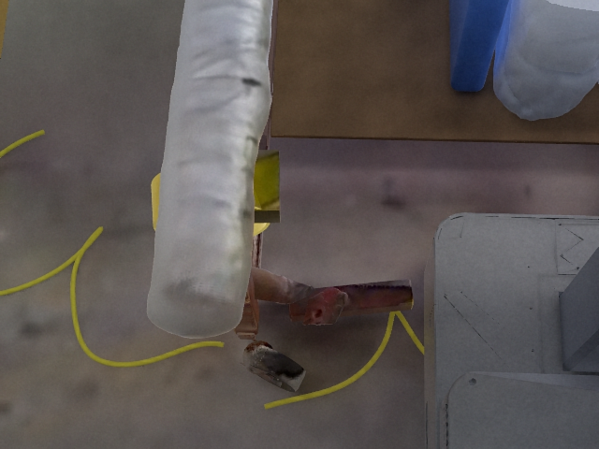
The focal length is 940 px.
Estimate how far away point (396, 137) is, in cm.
167.7
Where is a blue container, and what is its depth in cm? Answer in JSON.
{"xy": [475, 20], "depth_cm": 147.8}
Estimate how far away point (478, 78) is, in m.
1.646
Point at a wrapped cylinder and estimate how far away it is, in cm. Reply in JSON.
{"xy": [220, 213], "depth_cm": 86.8}
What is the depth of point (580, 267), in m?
1.449
